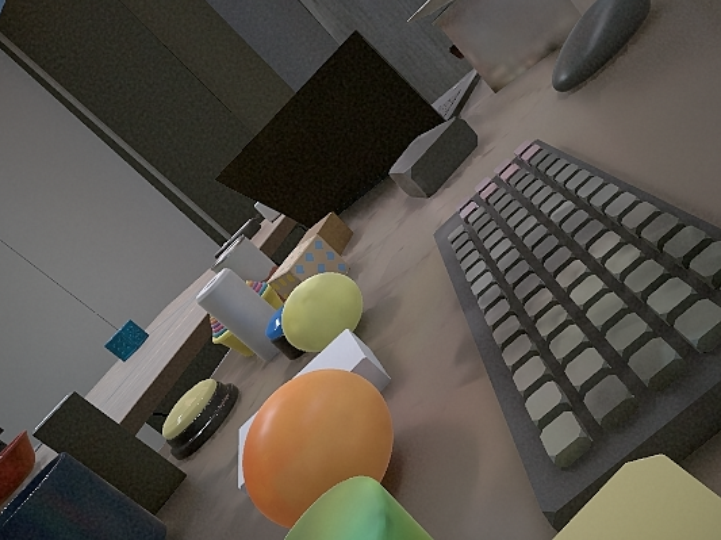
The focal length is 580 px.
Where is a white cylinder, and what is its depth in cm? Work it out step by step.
Location: (231, 288)
Edges: (231, 332), (261, 297)
Size in pixels = sqrt((261 - 231)**2 + (332 - 297)**2) = 46 px
Physical size ~ 4.5 cm
Depth = focal length * physical size / size in pixels = 580 * 4.5 / 46 = 56.7 cm
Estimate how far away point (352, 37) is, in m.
0.633
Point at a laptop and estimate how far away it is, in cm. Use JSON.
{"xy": [294, 150], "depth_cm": 78.5}
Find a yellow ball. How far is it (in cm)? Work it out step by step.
Location: (338, 302)
Edges: (284, 334), (357, 286)
Size in pixels = sqrt((357 - 284)**2 + (334 - 286)**2) = 87 px
Physical size ~ 6.9 cm
Depth = focal length * physical size / size in pixels = 580 * 6.9 / 87 = 46.0 cm
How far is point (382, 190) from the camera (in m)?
0.830
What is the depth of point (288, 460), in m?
0.244
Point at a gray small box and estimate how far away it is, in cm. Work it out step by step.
Location: (433, 154)
Edges: (403, 190), (465, 121)
Size in pixels = sqrt((465 - 403)**2 + (190 - 121)**2) = 93 px
Physical size ~ 10.4 cm
Depth = focal length * physical size / size in pixels = 580 * 10.4 / 93 = 64.9 cm
